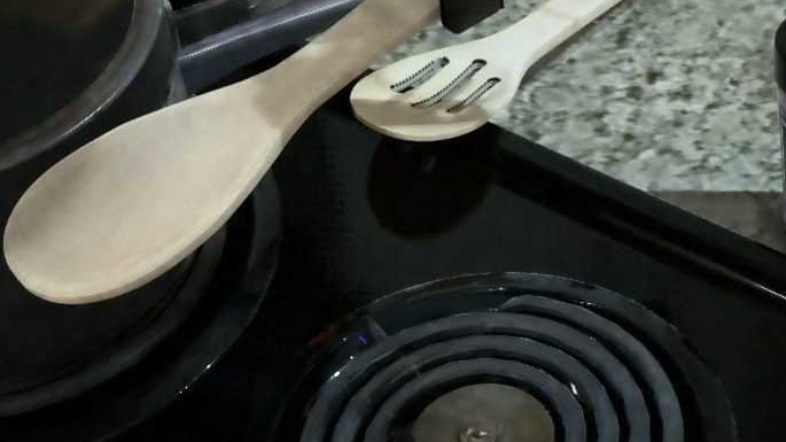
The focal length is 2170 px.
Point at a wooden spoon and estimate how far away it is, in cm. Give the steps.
Position in the image: (125, 235)
Opposite edges: (14, 274), (419, 31)
Span in pixels = √((419 − 14)² + (274 − 31)²) = 472 px
Physical span ≈ 15.4 cm
Distance = focal length × physical span ÷ span in pixels = 2170 × 15.4 ÷ 472 = 70.8 cm
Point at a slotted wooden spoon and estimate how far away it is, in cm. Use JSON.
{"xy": [372, 108], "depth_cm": 91.8}
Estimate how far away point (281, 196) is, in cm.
92.7
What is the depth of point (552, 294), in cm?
86.0
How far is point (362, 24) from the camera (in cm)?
71.9
